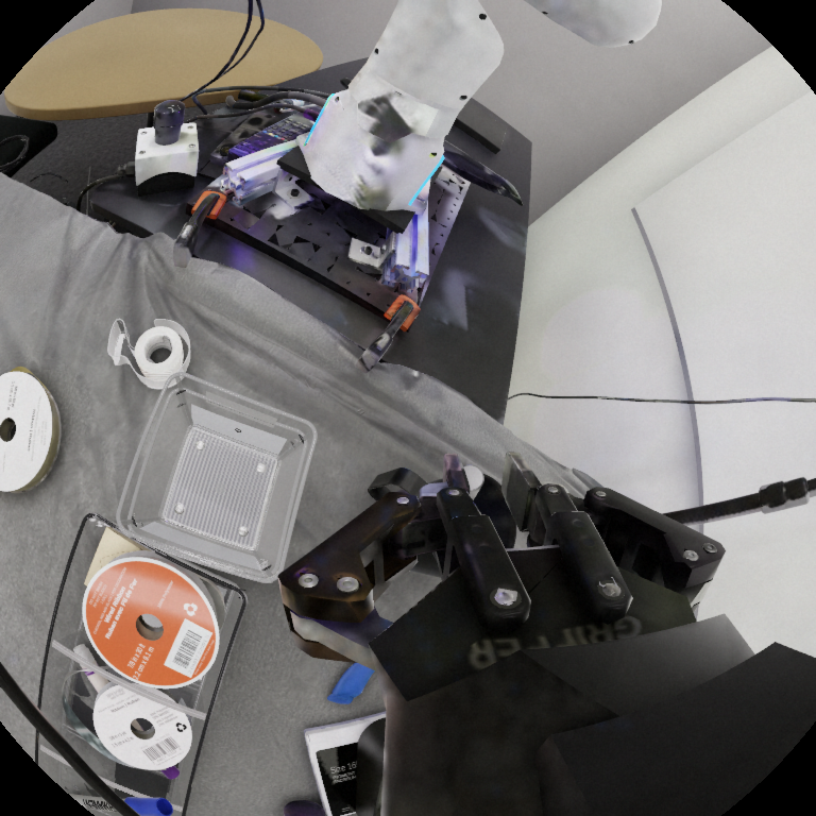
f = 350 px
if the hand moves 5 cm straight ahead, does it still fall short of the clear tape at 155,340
Yes.
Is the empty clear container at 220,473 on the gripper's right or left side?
Left.
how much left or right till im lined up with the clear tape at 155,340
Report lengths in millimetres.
Left 256 mm.
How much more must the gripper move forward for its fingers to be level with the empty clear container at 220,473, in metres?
Roughly 0.059 m.
